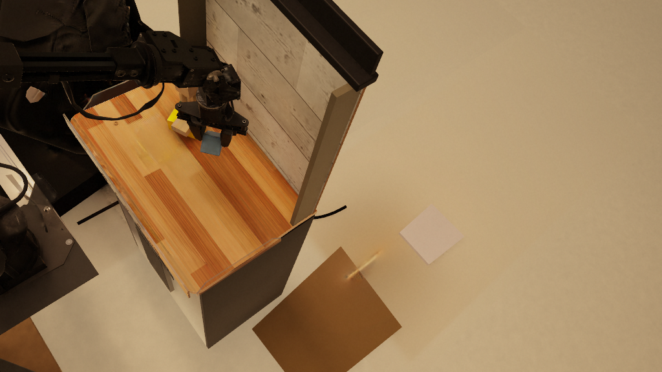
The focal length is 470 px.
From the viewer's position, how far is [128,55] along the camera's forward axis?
48.1 centimetres

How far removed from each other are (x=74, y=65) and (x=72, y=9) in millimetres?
592

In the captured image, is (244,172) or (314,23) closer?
(314,23)

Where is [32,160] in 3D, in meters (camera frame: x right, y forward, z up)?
(-0.661, 1.046, 0.057)

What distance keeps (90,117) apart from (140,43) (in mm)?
93

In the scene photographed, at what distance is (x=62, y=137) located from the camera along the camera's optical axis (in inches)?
40.54

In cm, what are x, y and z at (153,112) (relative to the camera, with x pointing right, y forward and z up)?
(-32.3, 86.0, 13.4)

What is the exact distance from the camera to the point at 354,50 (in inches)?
20.16

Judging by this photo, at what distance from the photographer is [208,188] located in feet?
2.663

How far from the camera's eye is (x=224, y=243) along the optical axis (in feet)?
2.530

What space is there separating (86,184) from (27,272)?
0.668 metres

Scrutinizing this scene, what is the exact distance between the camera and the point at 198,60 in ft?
1.735

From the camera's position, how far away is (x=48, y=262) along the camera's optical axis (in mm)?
683

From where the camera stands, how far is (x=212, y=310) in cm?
88.6

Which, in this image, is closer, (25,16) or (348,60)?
(348,60)

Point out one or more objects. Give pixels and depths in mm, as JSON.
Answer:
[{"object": "blue block", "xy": [211, 146], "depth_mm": 707}]

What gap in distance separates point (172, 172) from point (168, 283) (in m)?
0.312
